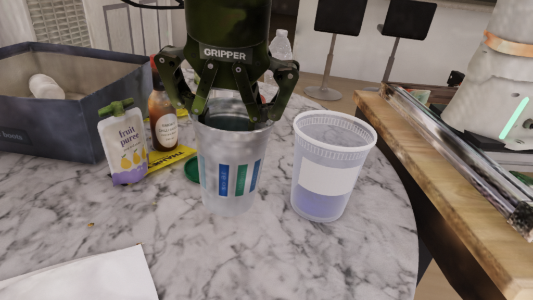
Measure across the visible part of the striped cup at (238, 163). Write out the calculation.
Actual size ≈ 14.2 cm
Edge pixels: (229, 97), (246, 211)
Size in the image = √((246 − 229)² + (211 − 97)²) = 115 px
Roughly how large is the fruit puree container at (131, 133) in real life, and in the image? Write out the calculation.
Actual size ≈ 10.9 cm
Edge pixels: (118, 116), (136, 182)
Size in the image = √((136 − 118)² + (182 − 116)²) = 68 px
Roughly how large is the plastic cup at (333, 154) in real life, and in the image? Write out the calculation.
Actual size ≈ 16.7 cm
Edge pixels: (331, 221), (335, 111)
Size in the image = √((335 − 331)² + (221 − 111)²) = 110 px
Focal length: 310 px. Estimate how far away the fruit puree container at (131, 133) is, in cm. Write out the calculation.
Depth = focal length × actual size ÷ size in the image = 310 × 10.9 ÷ 68 = 49.7 cm
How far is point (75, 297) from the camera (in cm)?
32.0
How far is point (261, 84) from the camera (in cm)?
97.5
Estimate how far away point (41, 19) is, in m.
1.32
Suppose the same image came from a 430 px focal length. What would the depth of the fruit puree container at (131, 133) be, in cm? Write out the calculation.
Depth = focal length × actual size ÷ size in the image = 430 × 10.9 ÷ 68 = 68.9 cm
